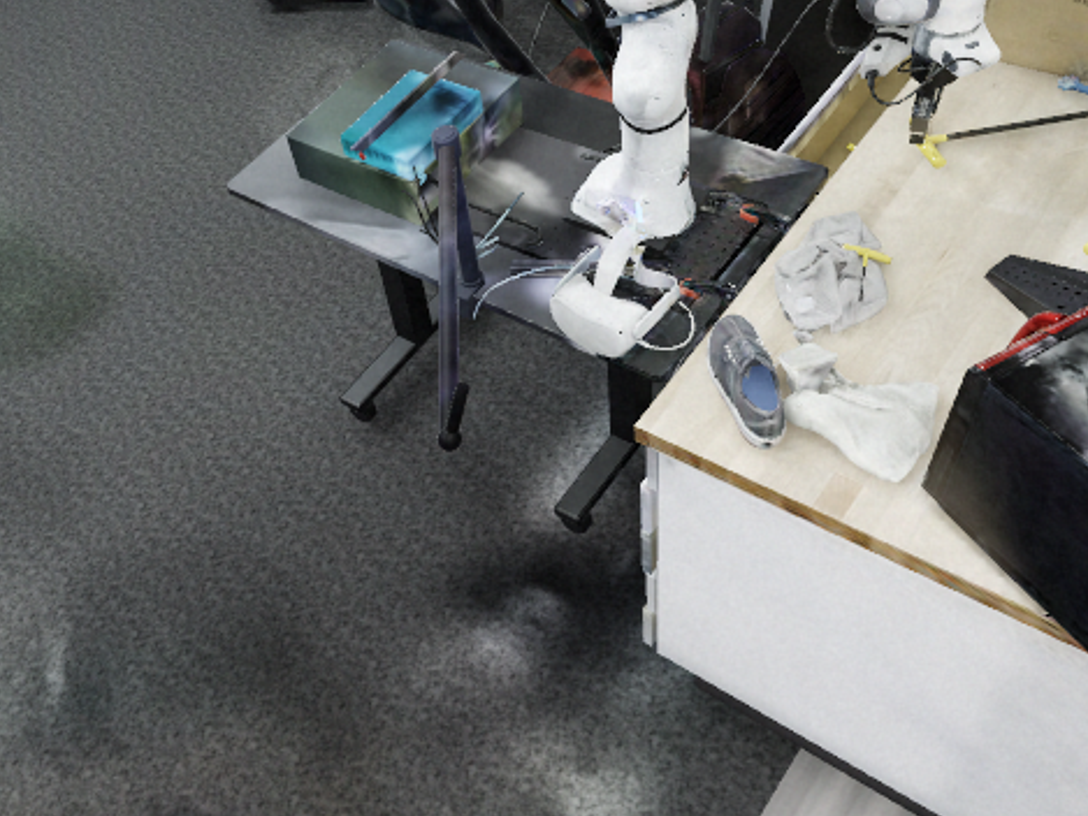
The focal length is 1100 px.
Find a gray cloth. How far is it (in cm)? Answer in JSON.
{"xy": [822, 286], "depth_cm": 167.8}
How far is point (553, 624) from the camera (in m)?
2.433
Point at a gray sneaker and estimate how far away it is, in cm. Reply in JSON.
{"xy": [729, 362], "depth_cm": 161.7}
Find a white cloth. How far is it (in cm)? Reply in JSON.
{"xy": [891, 441], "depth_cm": 151.1}
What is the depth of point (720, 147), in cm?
214.6
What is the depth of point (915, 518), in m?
1.472
